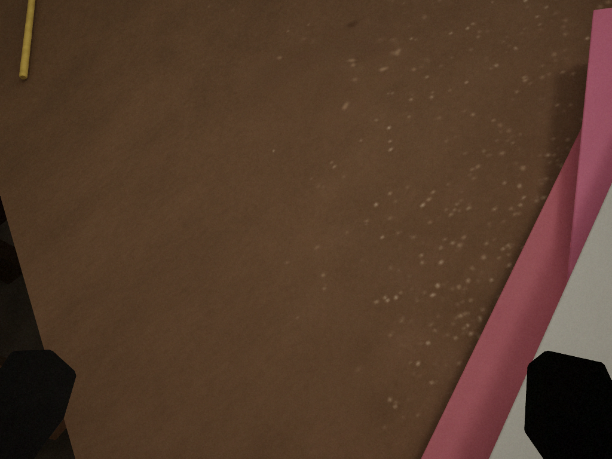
Out of the spot at pixel (2,257) and the yellow pencil at (27,39), which one is the farther away?

The spot at pixel (2,257).

From this vantage point, how far off is the spot at pixel (541,403)? (in centimetres) Say it as you would aloud.

Twelve centimetres.

what is distance of the spot at pixel (569,444) to the camera
(in centimetres) Say it as you would aloud.

Eleven centimetres.

Are the camera and the spot at pixel (586,235) separated by more than 64 centimetres?

No.

Depth estimate for the spot at pixel (559,214), please. (in centimetres) Say it as you would aloud.

Thirty centimetres.

Range to the spot at pixel (586,236)? (in centimetres) Say it as you would aloud.

Twenty-seven centimetres.

what depth is the spot at pixel (596,421) at
(in centimetres) Say it as you would aloud.

Ten centimetres.

distance from the spot at pixel (569,444) to the spot at pixel (541,403)? (in centimetres) Say it as you would aloud.

One centimetre.

